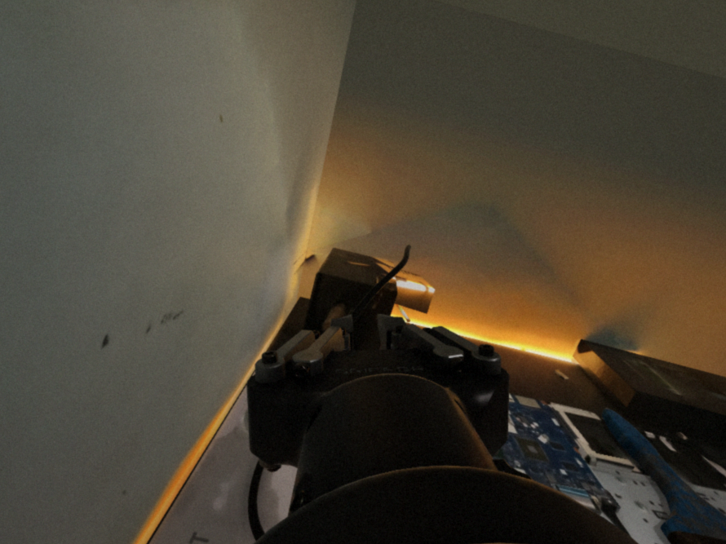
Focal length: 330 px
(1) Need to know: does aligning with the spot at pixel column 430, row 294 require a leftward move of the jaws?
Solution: No.
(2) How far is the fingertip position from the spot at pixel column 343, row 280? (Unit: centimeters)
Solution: Measured from the fingertips, the spot at pixel column 343, row 280 is 15.3 centimeters away.
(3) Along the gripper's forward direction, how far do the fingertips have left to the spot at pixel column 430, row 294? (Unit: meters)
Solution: The along-axis distance from the fingertips to the spot at pixel column 430, row 294 works out to 0.202 meters.
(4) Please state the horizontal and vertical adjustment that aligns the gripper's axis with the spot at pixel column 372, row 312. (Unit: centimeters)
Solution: The in-plane displacement from the gripper axis to the spot at pixel column 372, row 312 amounts to 1.7 centimeters to the right and 3.7 centimeters down.
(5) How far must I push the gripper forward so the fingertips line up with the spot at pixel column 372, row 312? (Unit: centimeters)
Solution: To be level with the spot at pixel column 372, row 312, the gripper must still advance 15.7 centimeters.
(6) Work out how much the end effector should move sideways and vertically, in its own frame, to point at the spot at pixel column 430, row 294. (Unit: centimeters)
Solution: The in-plane displacement from the gripper axis to the spot at pixel column 430, row 294 amounts to 9.8 centimeters to the right and 2.5 centimeters down.
